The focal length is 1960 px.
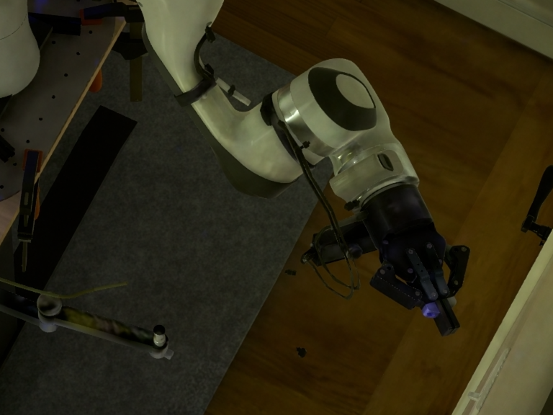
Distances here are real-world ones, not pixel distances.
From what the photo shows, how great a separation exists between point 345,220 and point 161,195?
4.611 feet

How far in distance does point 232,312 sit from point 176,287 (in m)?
0.112

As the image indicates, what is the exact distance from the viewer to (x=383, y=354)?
140.68 inches

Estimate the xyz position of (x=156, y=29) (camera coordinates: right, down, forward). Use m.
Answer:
(-0.134, -0.198, 2.189)

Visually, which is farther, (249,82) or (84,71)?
(249,82)

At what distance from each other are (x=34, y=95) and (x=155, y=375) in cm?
83.5

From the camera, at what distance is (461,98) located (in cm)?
381.4

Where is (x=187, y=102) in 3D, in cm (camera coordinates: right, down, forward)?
(-10.2, -12.0, 224.0)

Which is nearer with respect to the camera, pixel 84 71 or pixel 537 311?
pixel 537 311

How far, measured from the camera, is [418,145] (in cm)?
376.1

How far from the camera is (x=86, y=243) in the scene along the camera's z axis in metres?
3.600

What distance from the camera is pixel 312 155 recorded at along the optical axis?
225.6cm

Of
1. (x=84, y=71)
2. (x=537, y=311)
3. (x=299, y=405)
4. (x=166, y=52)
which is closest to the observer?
(x=537, y=311)

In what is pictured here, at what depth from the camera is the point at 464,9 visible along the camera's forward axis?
3872mm

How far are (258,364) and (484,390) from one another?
1495mm

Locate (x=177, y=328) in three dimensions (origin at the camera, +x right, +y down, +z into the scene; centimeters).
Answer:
(-17.9, 22.0, 354.8)

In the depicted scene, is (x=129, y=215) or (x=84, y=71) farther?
(x=129, y=215)

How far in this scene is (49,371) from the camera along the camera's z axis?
3490 millimetres

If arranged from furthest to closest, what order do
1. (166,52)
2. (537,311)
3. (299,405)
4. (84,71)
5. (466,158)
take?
1. (466,158)
2. (299,405)
3. (84,71)
4. (166,52)
5. (537,311)

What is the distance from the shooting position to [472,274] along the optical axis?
365.8 centimetres

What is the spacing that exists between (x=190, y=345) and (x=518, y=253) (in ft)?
2.124

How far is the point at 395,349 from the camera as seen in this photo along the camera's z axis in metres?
3.580

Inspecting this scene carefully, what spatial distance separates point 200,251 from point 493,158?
1.977 ft
